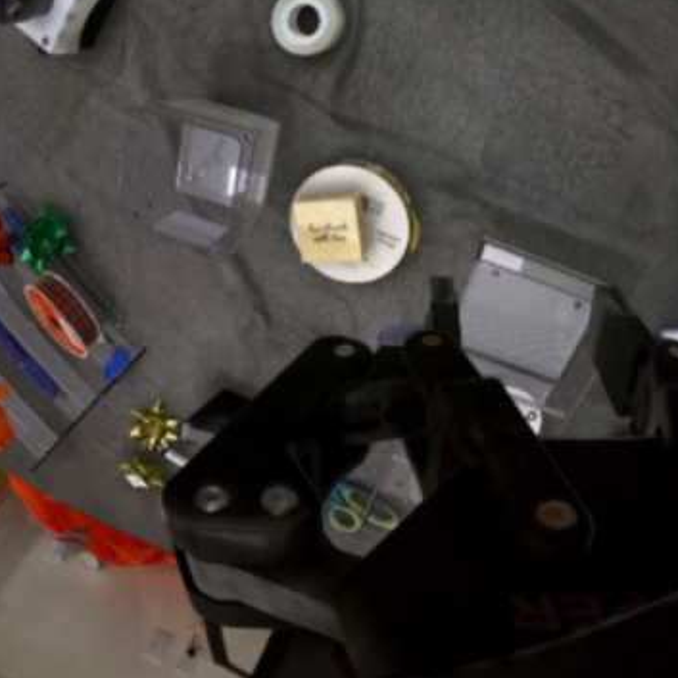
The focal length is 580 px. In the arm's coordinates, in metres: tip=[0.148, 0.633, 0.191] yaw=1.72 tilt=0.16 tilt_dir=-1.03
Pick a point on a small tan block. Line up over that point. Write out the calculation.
Small tan block: pixel (317, 231)
Going straight down, the gripper lands at: (520, 128)
Offset right in the image ≈ -0.144 m
Offset up in the image ≈ -0.085 m
Image right, in the arm's axes = (cos(yaw), sin(yaw)) = (cos(1.72), sin(1.72)) = (-0.149, 0.989)
Image up, in the arm's axes = (-sin(yaw), cos(yaw)) = (-0.989, -0.149)
Move = offset right × image right + offset up × image up = -0.144 × (-0.149, 0.989) + (-0.085) × (-0.989, -0.149) = (0.106, -0.130) m
Target = tip + move = (0.148, 0.633) + (0.106, -0.130) = (0.254, 0.503) m
Length of the move = √(0.106² + (-0.130)²) = 0.168 m
Lined up before moving (within 0.02 m)? 0.168 ≥ 0.02, so no
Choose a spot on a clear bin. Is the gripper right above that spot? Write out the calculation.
Clear bin: pixel (169, 179)
Going straight down, the gripper lands at: (520, 128)
Offset right in the image ≈ -0.282 m
Offset up in the image ≈ -0.059 m
Image right, in the arm's axes = (cos(yaw), sin(yaw)) = (cos(1.72), sin(1.72)) = (-0.149, 0.989)
Image up, in the arm's axes = (-sin(yaw), cos(yaw)) = (-0.989, -0.149)
Move = offset right × image right + offset up × image up = -0.282 × (-0.149, 0.989) + (-0.059) × (-0.989, -0.149) = (0.100, -0.270) m
Target = tip + move = (0.148, 0.633) + (0.100, -0.270) = (0.248, 0.363) m
Length of the move = √(0.100² + (-0.270)²) = 0.288 m
Lined up (within 0.02 m)? 0.288 ≥ 0.02, so no
